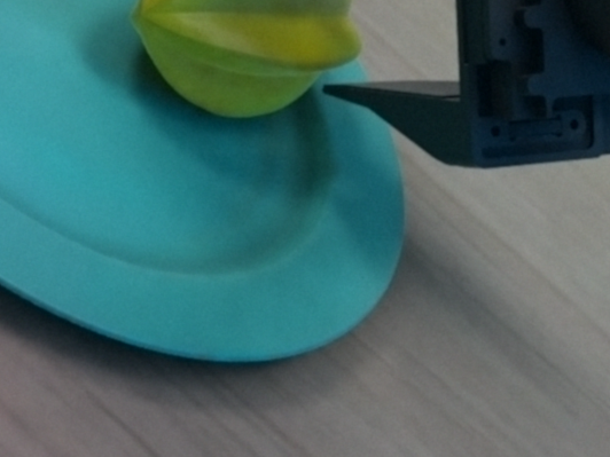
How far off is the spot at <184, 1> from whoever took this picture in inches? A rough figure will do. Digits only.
26
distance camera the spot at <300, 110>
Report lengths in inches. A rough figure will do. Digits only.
29
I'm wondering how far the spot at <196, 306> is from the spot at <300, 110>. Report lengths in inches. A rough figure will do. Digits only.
5
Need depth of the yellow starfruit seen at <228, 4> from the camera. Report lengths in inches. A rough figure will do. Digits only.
26
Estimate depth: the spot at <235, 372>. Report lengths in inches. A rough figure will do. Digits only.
25
